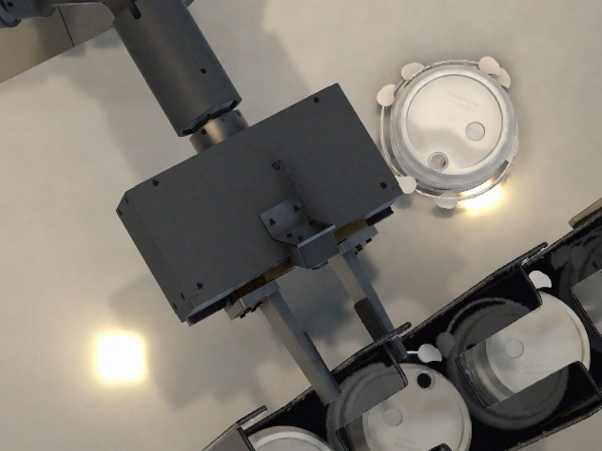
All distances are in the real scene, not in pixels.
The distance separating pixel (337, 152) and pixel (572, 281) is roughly 0.8 feet.
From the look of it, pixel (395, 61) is 4.4 feet from the camera.
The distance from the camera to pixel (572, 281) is 4.1 feet.
